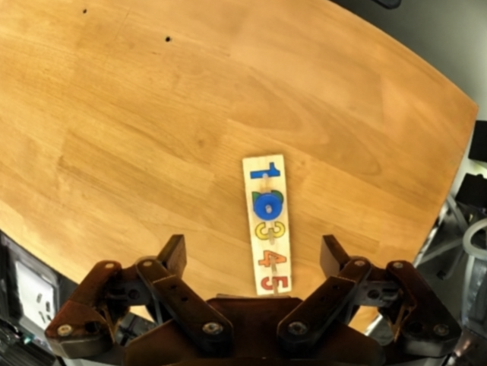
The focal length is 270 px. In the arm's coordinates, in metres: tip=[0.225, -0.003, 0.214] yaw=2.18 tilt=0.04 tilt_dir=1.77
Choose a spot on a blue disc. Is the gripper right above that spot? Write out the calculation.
Blue disc: at (260, 204)
Going straight down, the gripper lands at: (247, 180)
Gap right in the picture ≈ 0.018 m
Gap up in the picture ≈ -0.030 m
Picture right, in the arm's axes = (cos(yaw), sin(yaw)) = (cos(2.18), sin(2.18)) = (-0.572, 0.820)
Picture up, in the arm's axes = (-sin(yaw), cos(yaw)) = (-0.820, -0.572)
Move = gap right × picture right + gap up × picture up = 0.018 × (-0.572, 0.820) + (-0.030) × (-0.820, -0.572) = (0.014, 0.032) m
New position = tip + move = (0.225, -0.003) + (0.014, 0.032) = (0.239, 0.029) m
Length of the move = √(0.014² + 0.032²) = 0.035 m
Lined up (within 0.02 m)? 0.035 ≥ 0.02, so no
